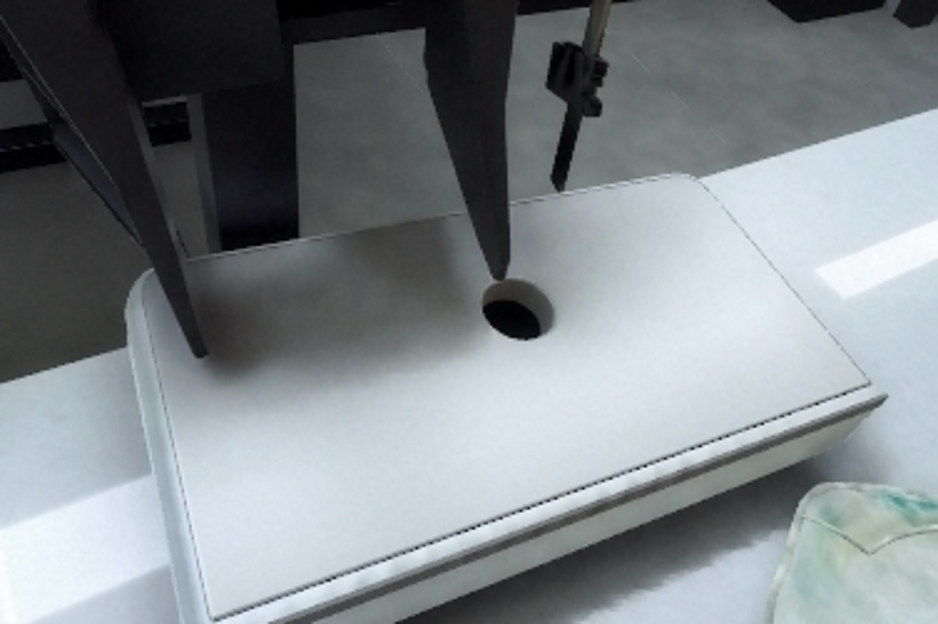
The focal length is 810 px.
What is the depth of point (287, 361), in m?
0.191
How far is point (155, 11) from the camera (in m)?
0.196
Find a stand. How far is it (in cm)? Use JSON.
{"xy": [426, 418], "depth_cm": 18.8}
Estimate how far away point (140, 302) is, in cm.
19.4
